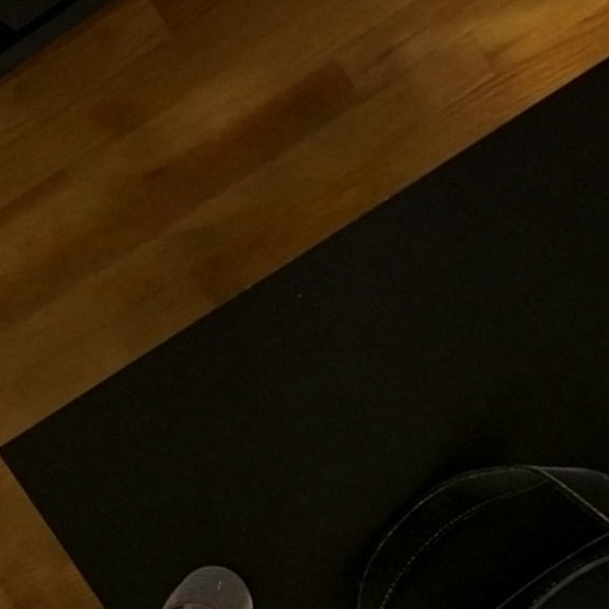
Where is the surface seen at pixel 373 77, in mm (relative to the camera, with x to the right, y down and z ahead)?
(80, -259, 1157)

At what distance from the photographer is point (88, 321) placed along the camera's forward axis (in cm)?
118.4

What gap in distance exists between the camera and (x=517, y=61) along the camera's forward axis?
3.768 feet

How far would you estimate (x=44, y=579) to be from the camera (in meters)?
1.200

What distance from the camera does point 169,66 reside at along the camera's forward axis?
1.168 metres

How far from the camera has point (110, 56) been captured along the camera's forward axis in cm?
117.0

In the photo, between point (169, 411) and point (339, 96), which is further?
point (339, 96)

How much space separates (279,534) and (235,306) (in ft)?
0.572

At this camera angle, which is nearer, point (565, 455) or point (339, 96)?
point (565, 455)

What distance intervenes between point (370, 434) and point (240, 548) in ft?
0.431

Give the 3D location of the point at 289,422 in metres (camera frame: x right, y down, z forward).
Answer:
(-0.011, 0.088, 0.729)

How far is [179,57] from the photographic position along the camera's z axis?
45.94 inches

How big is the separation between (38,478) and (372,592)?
0.866ft

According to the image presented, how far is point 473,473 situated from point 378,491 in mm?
93

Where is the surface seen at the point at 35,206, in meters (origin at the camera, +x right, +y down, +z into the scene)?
(-0.315, -0.114, 1.182)

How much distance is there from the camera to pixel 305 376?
72.8 centimetres

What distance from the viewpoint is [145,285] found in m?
1.179

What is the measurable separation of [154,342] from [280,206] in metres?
0.220

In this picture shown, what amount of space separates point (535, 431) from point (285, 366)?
0.629 feet

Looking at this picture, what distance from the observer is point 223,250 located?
1173 mm
